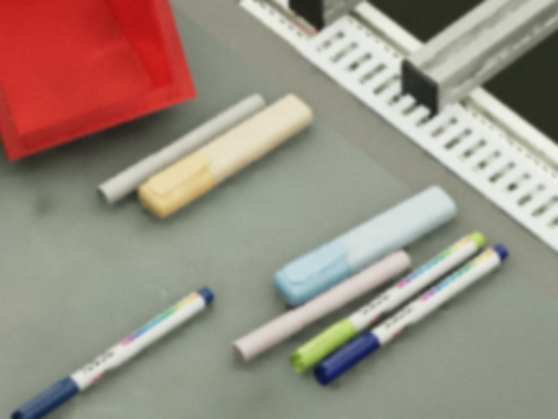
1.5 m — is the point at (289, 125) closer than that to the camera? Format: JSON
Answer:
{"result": false}
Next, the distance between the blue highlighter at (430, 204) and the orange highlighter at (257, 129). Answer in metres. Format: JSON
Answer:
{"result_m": 0.12}
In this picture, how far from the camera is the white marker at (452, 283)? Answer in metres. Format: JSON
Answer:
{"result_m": 2.20}
